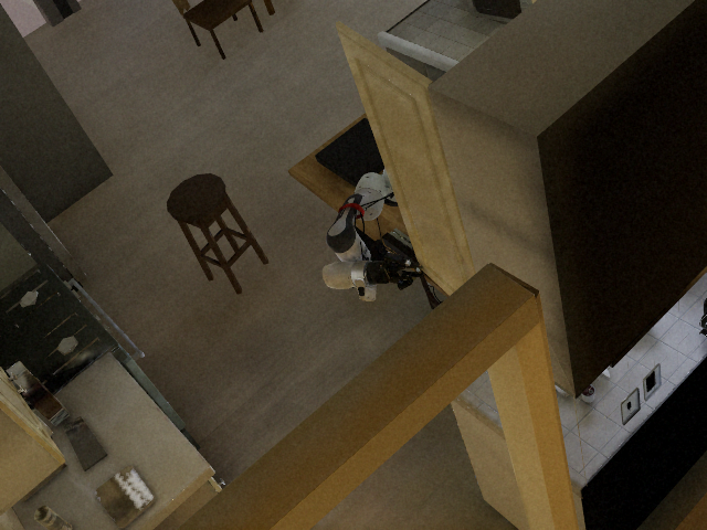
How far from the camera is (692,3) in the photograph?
162.7cm

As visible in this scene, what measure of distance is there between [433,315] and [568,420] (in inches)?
49.66

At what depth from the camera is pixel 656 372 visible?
2.463 meters

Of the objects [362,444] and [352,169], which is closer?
[362,444]

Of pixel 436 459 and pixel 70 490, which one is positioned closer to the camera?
pixel 70 490

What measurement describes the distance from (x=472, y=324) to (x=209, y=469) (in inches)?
65.71

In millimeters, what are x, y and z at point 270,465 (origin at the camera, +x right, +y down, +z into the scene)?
(-146, 350, 1443)

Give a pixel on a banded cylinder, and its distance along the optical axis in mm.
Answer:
(41, 512), 2766 mm

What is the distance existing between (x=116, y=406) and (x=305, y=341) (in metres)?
1.358

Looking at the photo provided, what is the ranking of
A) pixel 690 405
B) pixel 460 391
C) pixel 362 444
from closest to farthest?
pixel 362 444, pixel 460 391, pixel 690 405

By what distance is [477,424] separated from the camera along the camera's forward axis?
2880 mm

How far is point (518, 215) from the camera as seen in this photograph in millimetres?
1740

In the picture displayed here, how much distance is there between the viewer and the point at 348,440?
143.4cm

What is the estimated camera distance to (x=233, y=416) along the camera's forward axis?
13.689ft

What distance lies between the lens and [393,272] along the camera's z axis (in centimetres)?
256.1

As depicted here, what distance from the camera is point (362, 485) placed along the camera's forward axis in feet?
12.220

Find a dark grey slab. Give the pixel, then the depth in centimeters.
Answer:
[82,434], 313.2 centimeters

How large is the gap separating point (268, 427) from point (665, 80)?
9.367ft

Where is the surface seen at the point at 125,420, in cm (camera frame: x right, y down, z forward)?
(-86.6, 58.9, 313.5)
